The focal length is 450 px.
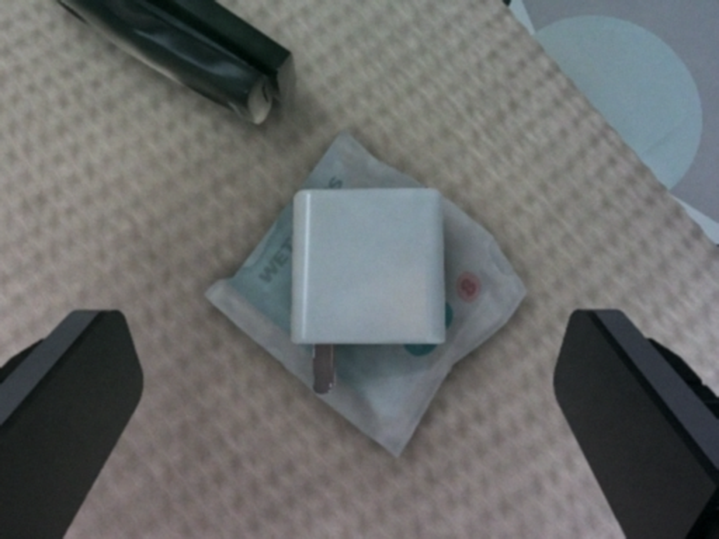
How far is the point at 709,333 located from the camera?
0.186m

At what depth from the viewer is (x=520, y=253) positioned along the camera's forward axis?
0.621 ft

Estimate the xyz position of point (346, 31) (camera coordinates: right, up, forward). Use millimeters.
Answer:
(-6, 106, 201)

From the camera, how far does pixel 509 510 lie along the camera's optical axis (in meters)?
0.177

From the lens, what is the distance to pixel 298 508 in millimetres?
176

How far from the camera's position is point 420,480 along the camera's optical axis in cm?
17.8

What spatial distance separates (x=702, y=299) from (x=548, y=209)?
7.3 cm

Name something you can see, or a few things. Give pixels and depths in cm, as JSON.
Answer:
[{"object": "white power adapter", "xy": [370, 270], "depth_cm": 14.6}, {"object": "black stapler", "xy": [180, 32], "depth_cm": 16.4}]

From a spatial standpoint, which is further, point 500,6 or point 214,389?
point 500,6

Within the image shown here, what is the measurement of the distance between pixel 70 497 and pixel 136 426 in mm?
124

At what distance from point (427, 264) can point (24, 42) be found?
0.204 metres

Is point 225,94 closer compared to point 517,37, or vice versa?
point 225,94

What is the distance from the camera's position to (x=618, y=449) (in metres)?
0.068

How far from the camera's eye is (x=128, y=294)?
186 mm

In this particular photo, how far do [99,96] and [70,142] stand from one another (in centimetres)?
2.4

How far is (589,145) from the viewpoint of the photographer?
0.195m

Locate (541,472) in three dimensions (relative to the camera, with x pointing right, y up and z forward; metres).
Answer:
(0.072, -0.081, 0.179)

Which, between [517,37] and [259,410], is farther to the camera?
[517,37]
